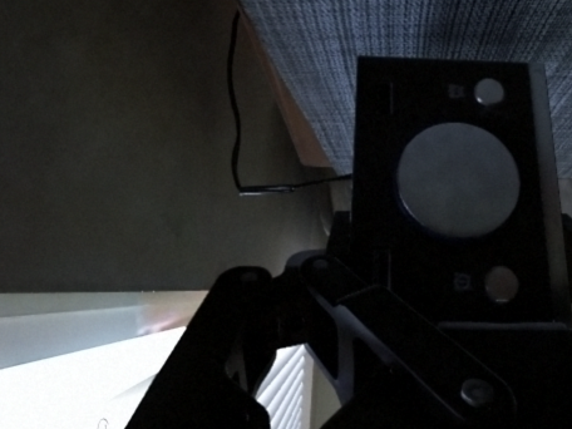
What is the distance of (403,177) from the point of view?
4.92 inches

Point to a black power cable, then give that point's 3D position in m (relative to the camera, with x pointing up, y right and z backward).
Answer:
[259, 191], at (0.013, -0.009, -0.206)

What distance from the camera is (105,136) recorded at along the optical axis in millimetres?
240

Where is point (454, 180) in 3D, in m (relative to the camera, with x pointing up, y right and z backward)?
(0.011, 0.055, -0.121)

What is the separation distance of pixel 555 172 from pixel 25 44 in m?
0.204

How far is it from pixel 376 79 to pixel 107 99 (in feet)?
0.516

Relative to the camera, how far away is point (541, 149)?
0.395ft

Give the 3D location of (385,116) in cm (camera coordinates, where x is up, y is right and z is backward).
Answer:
(3.4, 3.5, -13.3)

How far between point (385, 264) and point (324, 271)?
0.024 m

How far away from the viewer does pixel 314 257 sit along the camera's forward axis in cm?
11.9

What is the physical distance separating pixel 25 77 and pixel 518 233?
193mm

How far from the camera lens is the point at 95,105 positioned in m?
0.230

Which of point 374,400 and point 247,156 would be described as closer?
point 374,400

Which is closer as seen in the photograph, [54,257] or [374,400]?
[374,400]

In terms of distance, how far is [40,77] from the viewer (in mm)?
193

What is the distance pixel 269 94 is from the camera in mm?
617

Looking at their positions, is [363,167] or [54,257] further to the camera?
[54,257]

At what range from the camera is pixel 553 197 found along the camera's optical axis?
117mm
